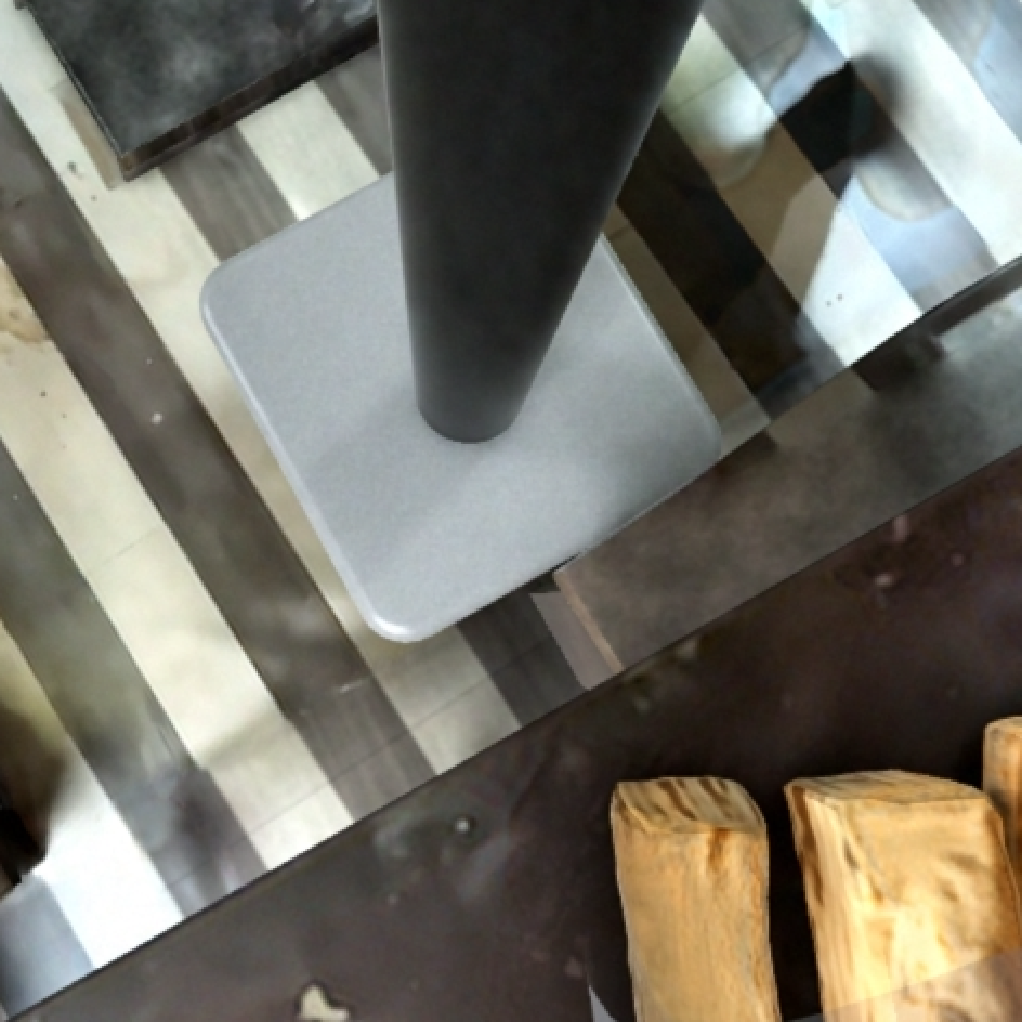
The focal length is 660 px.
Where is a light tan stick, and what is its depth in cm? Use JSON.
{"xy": [719, 906], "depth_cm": 14.9}
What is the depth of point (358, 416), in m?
0.770
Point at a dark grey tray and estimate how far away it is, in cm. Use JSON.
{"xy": [167, 35], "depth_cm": 108.3}
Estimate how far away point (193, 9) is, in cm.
108.6
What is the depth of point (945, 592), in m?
0.184
